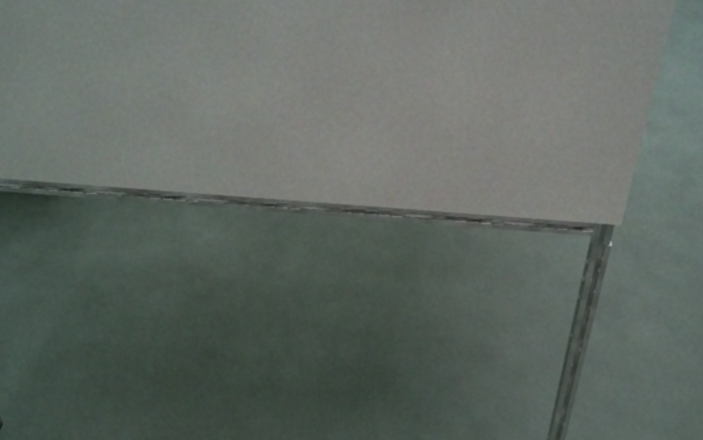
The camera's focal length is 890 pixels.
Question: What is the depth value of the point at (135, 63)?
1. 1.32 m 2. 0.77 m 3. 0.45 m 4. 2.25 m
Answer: 1. 1.32 m

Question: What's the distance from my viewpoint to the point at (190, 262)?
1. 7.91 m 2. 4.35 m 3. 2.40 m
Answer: 3. 2.40 m

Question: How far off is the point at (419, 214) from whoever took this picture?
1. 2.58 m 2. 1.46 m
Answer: 2. 1.46 m

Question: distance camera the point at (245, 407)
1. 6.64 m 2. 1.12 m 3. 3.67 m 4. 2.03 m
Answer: 4. 2.03 m

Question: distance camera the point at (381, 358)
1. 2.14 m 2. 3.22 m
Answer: 1. 2.14 m

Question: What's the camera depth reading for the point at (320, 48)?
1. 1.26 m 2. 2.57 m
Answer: 1. 1.26 m

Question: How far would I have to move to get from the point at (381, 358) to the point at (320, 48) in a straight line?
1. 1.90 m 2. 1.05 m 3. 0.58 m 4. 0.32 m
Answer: 2. 1.05 m

